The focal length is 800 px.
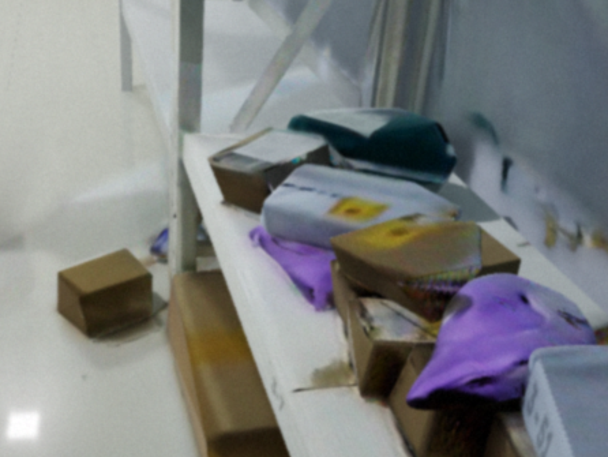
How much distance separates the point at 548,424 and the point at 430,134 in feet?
2.036

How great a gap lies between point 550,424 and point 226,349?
0.742 m

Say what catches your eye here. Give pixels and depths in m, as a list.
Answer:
- brown parcel (451, 251): 0.776 m
- purple bag parcel (515, 313): 0.699 m

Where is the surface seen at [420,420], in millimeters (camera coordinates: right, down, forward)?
(96, 158, 653)

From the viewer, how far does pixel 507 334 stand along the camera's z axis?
2.198 feet

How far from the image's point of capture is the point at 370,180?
102.2cm

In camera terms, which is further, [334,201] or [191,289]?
[191,289]

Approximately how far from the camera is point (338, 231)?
35.60 inches

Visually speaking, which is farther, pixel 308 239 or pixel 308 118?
pixel 308 118

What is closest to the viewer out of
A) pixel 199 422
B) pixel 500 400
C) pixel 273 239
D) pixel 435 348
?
pixel 500 400

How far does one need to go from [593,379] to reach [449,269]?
0.637 feet

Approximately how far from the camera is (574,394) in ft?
1.849

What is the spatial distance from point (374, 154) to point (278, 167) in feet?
0.481

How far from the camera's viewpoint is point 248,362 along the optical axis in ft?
3.944

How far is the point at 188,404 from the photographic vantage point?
121.4 cm

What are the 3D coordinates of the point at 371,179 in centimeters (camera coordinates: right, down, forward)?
(8.6, -6.2, 102.7)

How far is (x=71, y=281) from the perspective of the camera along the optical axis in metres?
1.415

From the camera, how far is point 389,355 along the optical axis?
704 mm
